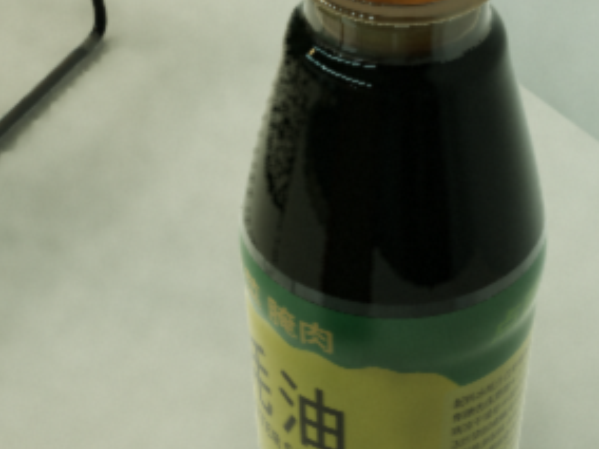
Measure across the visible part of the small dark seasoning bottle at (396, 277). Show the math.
Physical span ~ 5.1 cm
Endpoints: (242, 273), (539, 282)
Apparent span = sqrt((539 - 242)**2 + (282 - 273)**2) = 297 px
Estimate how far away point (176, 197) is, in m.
0.362
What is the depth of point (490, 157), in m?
0.200
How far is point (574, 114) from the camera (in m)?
0.393
